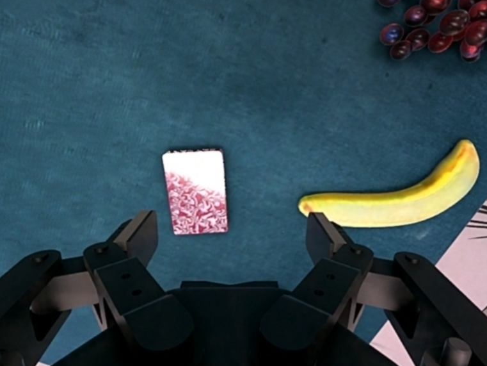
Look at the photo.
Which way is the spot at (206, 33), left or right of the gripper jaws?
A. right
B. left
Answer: B. left
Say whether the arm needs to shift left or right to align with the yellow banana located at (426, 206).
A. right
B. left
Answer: A. right
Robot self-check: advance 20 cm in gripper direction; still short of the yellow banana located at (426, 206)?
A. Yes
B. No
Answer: B. No
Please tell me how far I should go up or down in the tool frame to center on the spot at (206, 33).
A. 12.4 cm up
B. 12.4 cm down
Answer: A. 12.4 cm up
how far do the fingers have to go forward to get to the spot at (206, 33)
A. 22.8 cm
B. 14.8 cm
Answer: B. 14.8 cm
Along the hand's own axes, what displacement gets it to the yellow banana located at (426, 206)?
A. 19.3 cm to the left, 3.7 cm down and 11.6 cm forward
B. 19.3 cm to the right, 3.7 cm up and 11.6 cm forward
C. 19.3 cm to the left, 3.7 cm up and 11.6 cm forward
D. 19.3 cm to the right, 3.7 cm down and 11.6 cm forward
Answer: D. 19.3 cm to the right, 3.7 cm down and 11.6 cm forward
